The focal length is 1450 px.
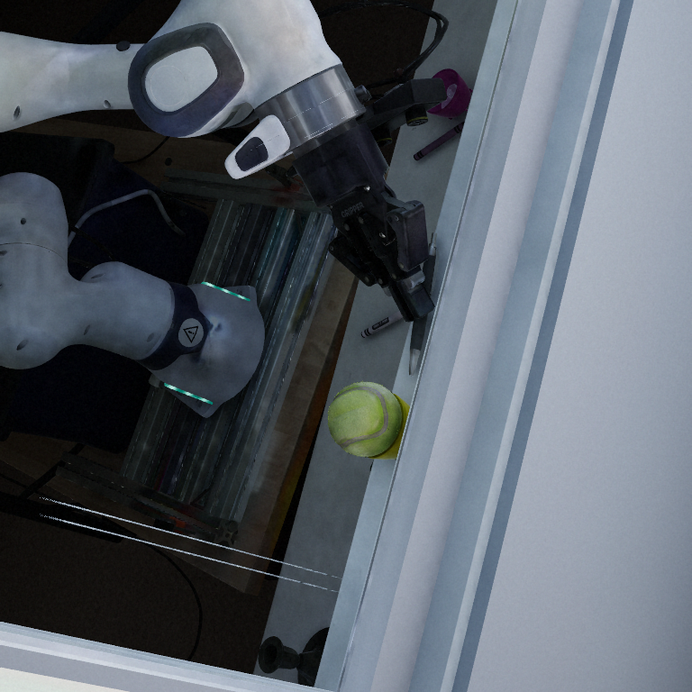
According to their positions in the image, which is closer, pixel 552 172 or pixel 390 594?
pixel 390 594

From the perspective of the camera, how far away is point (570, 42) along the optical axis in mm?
1285

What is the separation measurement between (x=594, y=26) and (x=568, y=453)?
0.376m

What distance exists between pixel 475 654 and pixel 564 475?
0.566 feet

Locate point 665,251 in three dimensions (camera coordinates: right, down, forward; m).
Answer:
(0.288, -0.085, 1.310)

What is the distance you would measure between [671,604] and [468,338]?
0.338m

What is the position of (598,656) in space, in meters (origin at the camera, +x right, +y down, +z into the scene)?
(0.221, 0.272, 1.271)

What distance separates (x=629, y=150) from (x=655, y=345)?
0.583ft

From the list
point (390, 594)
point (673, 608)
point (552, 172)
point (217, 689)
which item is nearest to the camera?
point (217, 689)

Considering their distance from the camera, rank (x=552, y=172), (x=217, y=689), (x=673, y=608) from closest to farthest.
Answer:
(x=217, y=689) < (x=552, y=172) < (x=673, y=608)

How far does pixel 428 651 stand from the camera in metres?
1.185

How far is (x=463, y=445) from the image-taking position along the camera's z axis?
3.995ft

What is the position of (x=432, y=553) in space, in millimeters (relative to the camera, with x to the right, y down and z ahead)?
(72, 172, 1199)

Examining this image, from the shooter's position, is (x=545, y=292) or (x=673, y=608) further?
(x=673, y=608)

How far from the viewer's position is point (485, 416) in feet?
4.005

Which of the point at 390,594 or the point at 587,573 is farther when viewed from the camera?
the point at 587,573

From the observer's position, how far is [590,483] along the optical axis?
1253 millimetres

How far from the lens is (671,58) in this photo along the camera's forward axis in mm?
1305

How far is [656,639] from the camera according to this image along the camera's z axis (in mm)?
1326

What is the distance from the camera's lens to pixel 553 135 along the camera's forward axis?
1.268 meters

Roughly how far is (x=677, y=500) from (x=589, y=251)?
0.263 metres

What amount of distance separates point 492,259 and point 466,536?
9.25 inches

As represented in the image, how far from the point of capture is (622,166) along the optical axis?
4.146 feet
